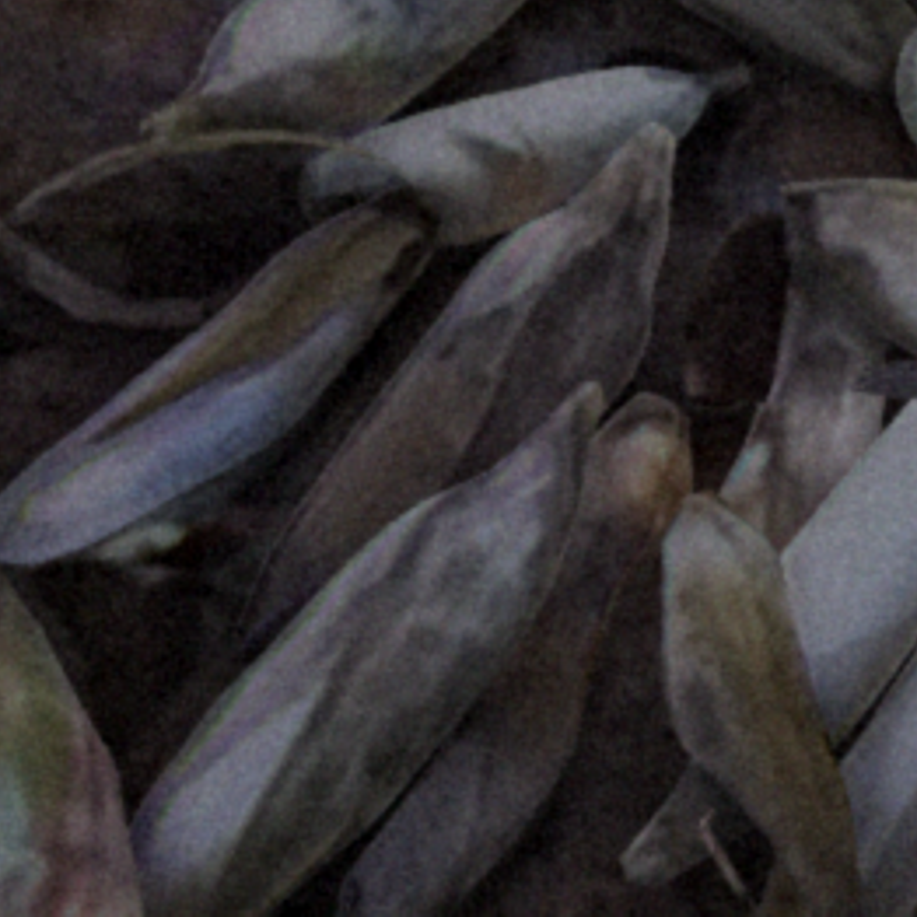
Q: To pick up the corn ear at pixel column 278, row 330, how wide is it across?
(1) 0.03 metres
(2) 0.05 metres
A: 2
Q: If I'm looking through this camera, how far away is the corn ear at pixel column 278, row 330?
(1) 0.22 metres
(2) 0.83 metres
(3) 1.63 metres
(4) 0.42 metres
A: 3
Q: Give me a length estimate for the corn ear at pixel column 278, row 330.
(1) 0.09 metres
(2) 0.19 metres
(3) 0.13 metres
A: 2
